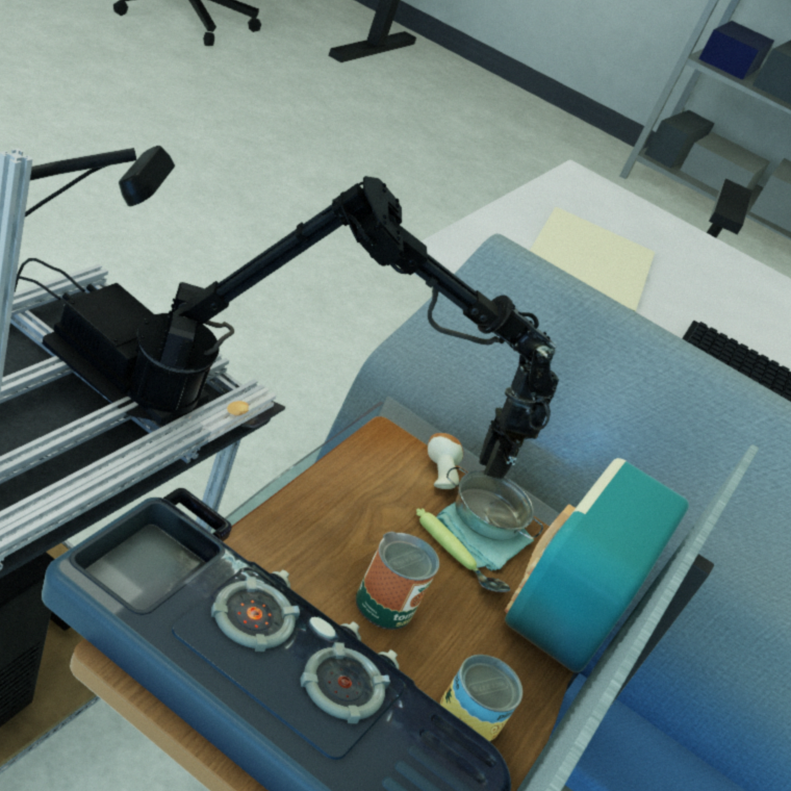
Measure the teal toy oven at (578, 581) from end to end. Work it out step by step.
Physical size ≈ 23.8 cm
Edge pixels: (536, 645), (649, 475)
Size in the image = √((649 − 536)² + (645 − 475)²) = 204 px
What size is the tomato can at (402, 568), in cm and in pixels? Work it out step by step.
Physical size ≈ 10.4 cm
Edge pixels: (376, 625), (418, 537)
Size in the image = √((418 − 376)² + (625 − 537)²) = 98 px
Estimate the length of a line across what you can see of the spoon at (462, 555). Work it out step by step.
Physical size ≈ 14.3 cm
Edge pixels: (416, 511), (501, 592)
Size in the image = √((501 − 416)² + (592 − 511)²) = 117 px
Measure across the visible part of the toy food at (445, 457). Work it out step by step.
Physical size ≈ 7.3 cm
Edge pixels: (445, 432), (445, 488)
Size in the image = 488 − 432 = 56 px
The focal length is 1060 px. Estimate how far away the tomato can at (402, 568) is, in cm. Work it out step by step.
Distance from the camera = focal length × physical size ÷ size in the image = 1060 × 10.4 ÷ 98 = 112.5 cm
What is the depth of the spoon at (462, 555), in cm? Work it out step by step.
Distance from the camera = focal length × physical size ÷ size in the image = 1060 × 14.3 ÷ 117 = 129.6 cm
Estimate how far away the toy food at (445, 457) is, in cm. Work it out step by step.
Distance from the camera = focal length × physical size ÷ size in the image = 1060 × 7.3 ÷ 56 = 138.2 cm
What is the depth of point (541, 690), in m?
1.134
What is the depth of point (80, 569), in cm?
101.7
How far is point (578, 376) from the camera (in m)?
1.477
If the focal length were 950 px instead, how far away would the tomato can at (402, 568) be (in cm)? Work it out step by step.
Distance from the camera = focal length × physical size ÷ size in the image = 950 × 10.4 ÷ 98 = 100.8 cm
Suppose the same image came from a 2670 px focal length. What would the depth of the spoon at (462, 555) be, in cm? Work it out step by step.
Distance from the camera = focal length × physical size ÷ size in the image = 2670 × 14.3 ÷ 117 = 326.3 cm
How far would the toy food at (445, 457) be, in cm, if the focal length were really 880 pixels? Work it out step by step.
Distance from the camera = focal length × physical size ÷ size in the image = 880 × 7.3 ÷ 56 = 114.7 cm
